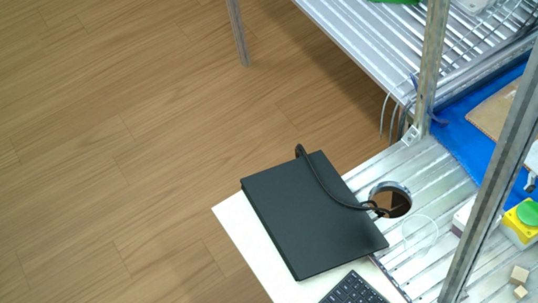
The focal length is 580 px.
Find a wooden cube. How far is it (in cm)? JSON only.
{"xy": [517, 274], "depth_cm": 118.9}
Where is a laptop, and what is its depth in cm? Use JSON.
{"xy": [327, 234], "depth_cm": 130.4}
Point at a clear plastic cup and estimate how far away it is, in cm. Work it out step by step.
Location: (419, 237)
Opposite edges: (401, 225), (431, 245)
Span in the image = √((431 - 401)² + (245 - 225)²) = 36 px
True span ≈ 7.2 cm
Distance = focal length · true span / span in the image = 580 · 7.2 / 36 = 116.0 cm
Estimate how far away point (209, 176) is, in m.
2.37
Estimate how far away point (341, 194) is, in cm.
135.8
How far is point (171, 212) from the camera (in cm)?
229.7
